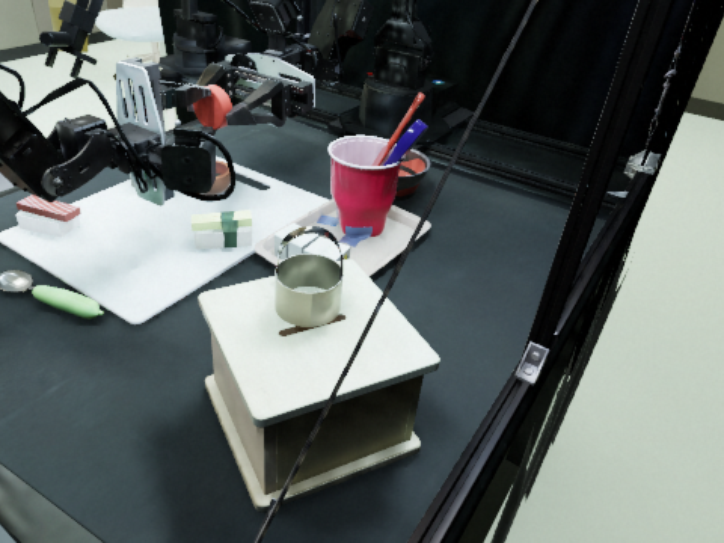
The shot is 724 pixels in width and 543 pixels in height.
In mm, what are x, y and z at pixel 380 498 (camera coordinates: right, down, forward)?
(15, 182, 462)

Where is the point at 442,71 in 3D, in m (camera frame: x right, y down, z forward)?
(0.167, -0.415, 1.205)

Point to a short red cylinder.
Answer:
[220, 104]

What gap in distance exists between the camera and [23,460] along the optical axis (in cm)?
45.8

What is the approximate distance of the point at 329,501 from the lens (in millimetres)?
456

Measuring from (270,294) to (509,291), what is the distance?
33.9 centimetres

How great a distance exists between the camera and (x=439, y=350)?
61.3cm

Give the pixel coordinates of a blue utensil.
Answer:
[408,138]

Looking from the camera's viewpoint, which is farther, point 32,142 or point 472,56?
point 472,56

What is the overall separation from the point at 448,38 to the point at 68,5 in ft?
2.354

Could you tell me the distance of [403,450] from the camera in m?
0.490

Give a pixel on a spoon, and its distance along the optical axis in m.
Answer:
(77, 305), 0.593 m

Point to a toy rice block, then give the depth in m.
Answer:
(36, 220), 0.709 m

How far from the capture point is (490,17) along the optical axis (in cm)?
108.9

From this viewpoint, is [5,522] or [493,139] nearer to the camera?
[5,522]

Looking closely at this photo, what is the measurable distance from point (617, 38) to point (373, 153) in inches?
19.37

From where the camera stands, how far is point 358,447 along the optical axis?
46.8cm

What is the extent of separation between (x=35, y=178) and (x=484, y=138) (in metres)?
0.847

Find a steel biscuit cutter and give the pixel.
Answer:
(299,306)

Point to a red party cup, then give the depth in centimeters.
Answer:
[350, 180], 71.7 centimeters

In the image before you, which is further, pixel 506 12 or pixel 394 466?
pixel 506 12

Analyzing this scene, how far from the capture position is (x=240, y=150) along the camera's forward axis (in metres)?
0.994

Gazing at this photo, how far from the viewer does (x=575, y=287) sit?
709 mm
